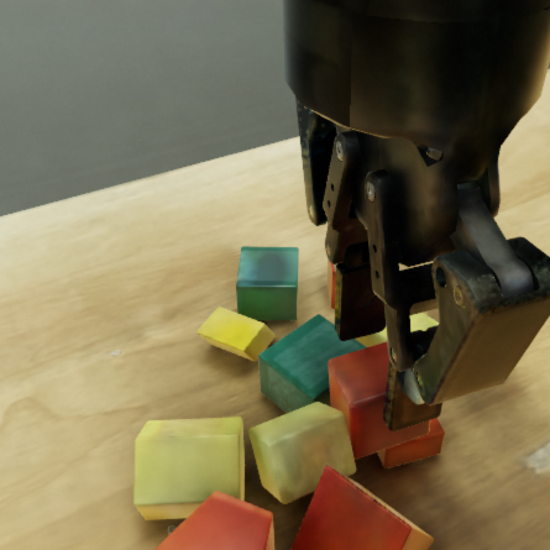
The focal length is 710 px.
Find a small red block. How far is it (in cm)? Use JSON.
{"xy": [415, 452], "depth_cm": 31.4}
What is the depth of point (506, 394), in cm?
35.2
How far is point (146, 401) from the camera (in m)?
0.34
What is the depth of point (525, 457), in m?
0.32
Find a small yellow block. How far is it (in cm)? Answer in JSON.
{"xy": [242, 338], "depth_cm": 34.8}
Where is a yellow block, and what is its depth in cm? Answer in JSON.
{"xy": [313, 439], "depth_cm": 28.2}
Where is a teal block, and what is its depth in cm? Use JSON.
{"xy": [277, 271], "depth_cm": 37.7}
